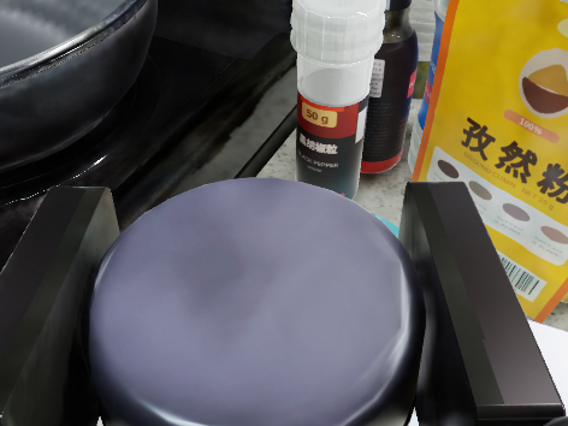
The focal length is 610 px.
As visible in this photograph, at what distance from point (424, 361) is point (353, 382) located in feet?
0.04

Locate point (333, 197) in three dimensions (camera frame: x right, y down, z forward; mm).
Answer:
(6, -2, 78)

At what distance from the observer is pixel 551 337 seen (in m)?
0.06

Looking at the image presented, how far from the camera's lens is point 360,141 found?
0.37 m

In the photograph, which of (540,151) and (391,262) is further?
(540,151)

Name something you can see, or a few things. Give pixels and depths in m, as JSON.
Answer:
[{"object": "frying pan", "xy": [17, 132], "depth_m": 0.303}, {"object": "pepper bottle", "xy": [336, 112], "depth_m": 0.341}]

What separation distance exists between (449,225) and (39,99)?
0.895 feet

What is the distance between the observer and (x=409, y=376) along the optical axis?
0.206ft

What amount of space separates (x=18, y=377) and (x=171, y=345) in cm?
1.5

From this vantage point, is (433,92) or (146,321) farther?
(433,92)

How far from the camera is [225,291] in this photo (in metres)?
0.07

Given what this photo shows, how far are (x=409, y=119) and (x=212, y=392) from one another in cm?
43.6

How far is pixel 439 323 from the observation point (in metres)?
0.06

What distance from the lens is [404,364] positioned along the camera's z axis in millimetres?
62

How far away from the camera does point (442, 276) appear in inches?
2.49

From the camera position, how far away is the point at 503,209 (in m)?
0.32

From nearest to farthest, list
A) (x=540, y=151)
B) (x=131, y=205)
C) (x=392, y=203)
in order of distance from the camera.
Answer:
(x=540, y=151), (x=131, y=205), (x=392, y=203)

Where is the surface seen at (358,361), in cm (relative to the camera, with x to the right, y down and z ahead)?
(0.7, 1.5, 6.1)
